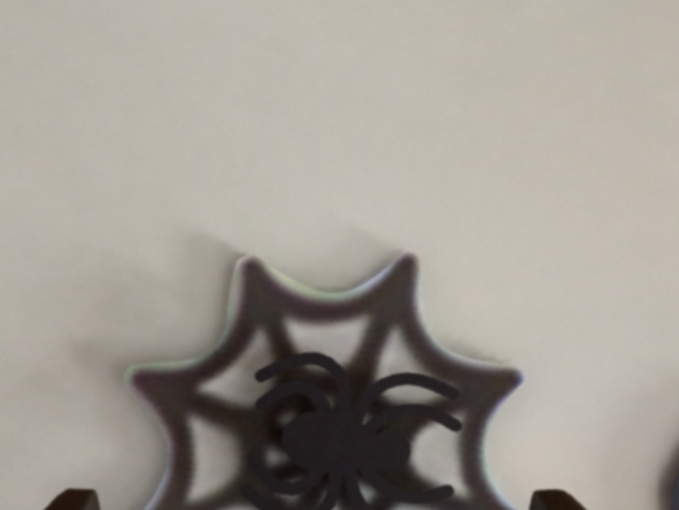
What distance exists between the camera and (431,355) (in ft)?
0.461

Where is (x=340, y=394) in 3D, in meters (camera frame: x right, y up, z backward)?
(0.000, -0.021, -0.136)

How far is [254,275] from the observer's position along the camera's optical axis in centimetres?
14.1

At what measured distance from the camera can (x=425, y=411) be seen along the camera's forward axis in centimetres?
13.6

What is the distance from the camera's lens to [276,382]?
0.458 ft

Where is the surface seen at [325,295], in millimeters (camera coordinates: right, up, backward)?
(-2, -6, -141)

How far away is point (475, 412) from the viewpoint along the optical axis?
0.140m

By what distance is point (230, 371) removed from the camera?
139 millimetres

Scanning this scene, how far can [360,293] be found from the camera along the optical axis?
0.141 meters

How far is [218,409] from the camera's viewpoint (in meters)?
0.139

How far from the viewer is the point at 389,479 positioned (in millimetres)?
138

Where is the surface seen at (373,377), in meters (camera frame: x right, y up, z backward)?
(0.005, -0.019, -0.140)

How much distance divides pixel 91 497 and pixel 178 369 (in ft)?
0.189
